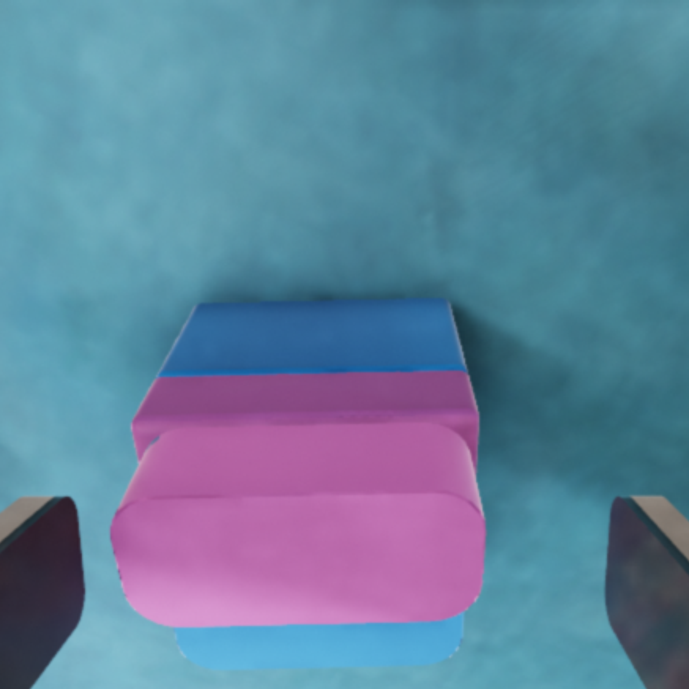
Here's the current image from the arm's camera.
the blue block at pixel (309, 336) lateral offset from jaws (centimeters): left: 1.0
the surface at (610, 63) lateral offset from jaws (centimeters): right: 5.6
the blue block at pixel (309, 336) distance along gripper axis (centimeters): 4.9
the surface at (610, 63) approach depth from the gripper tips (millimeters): 56
